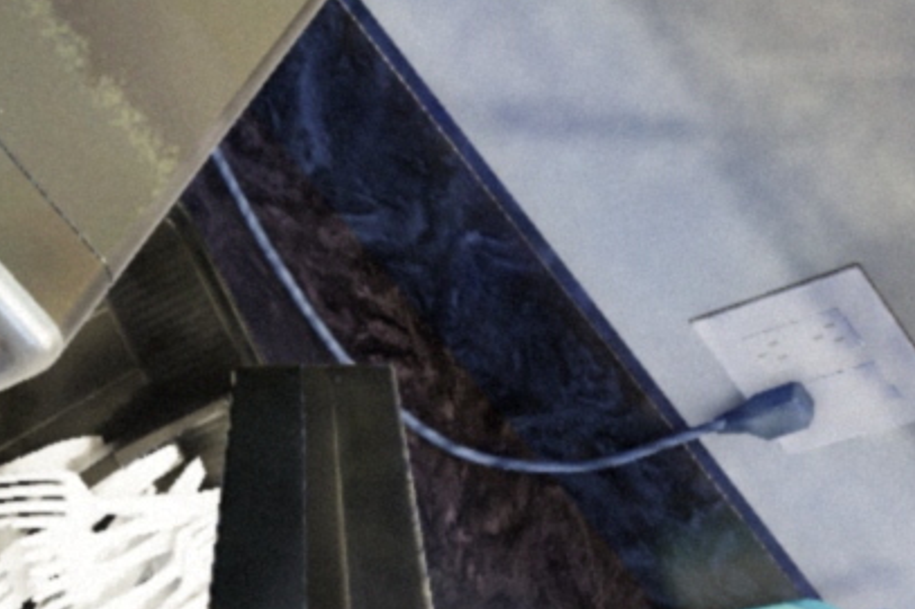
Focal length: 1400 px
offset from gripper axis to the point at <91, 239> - Left by 1.7 inches, then down by 1.6 inches
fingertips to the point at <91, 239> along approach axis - 7.8 inches
